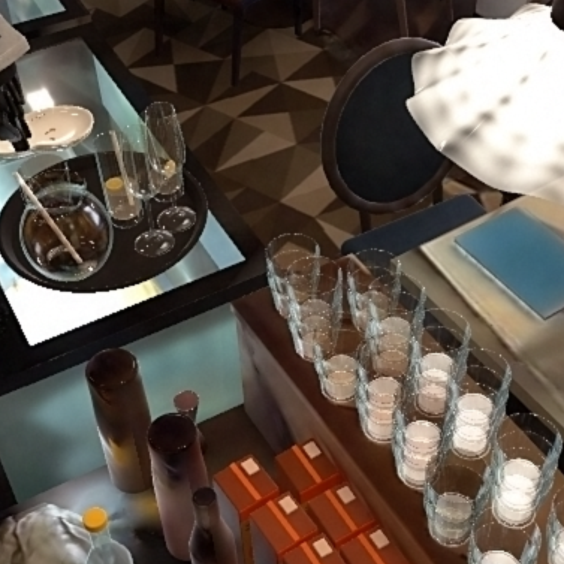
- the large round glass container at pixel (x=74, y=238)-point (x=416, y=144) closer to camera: The large round glass container at pixel (x=74, y=238).
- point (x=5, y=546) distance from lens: 1.63 m.
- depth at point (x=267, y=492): 1.48 m.
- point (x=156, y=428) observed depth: 1.47 m.
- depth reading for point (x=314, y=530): 1.44 m.
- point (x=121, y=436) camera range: 1.61 m.
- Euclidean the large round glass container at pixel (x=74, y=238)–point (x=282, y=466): 0.47 m.
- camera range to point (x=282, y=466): 1.52 m.
